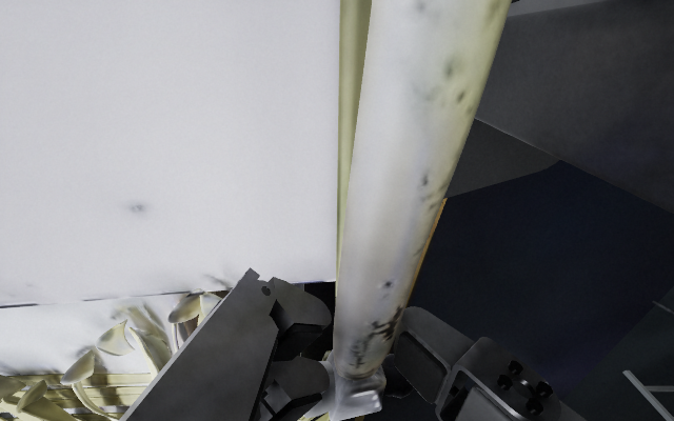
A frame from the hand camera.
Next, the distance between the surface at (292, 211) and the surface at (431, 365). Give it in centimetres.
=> 12 cm.
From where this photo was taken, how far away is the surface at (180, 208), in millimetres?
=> 164 mm.
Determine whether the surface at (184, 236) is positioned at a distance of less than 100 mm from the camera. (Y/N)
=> N.
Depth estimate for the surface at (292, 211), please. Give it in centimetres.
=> 17 cm.
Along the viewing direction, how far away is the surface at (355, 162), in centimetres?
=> 7 cm.
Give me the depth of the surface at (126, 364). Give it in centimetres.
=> 30 cm.
